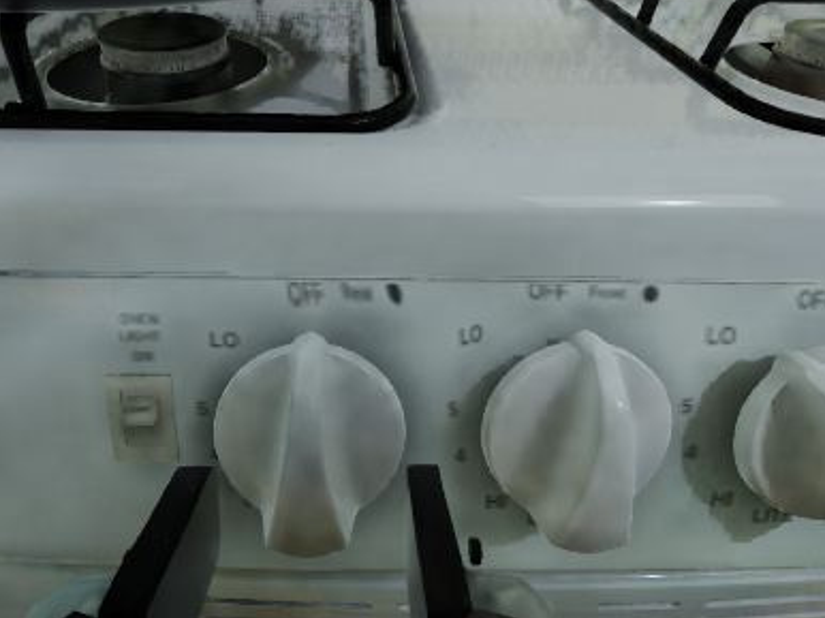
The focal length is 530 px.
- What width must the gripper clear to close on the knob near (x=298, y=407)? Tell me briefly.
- Something like 5.0 cm.
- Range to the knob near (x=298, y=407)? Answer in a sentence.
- The depth is 12.1 cm.
